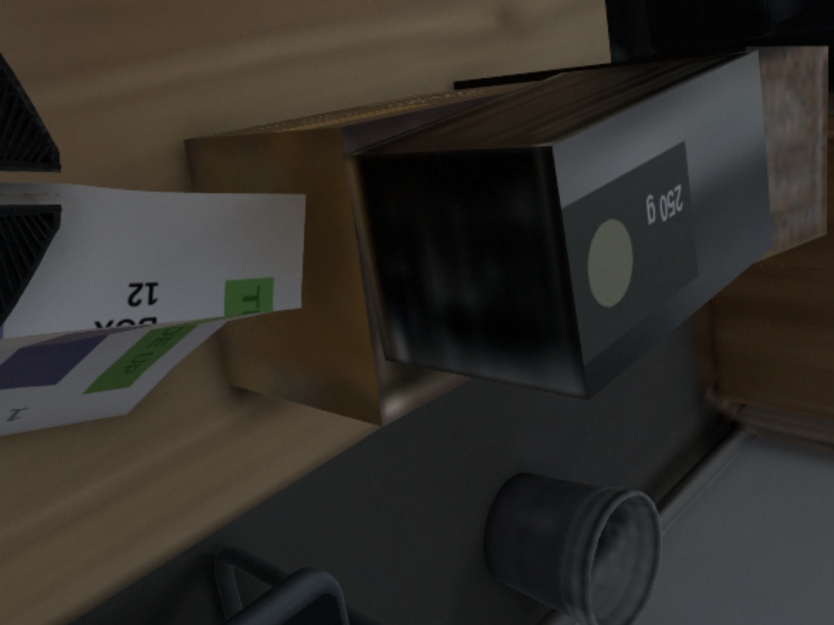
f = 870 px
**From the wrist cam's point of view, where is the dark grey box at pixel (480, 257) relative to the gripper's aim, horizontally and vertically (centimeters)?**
11.0 cm right / 1.4 cm down

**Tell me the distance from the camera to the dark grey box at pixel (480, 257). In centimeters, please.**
Roughly 25.3 cm

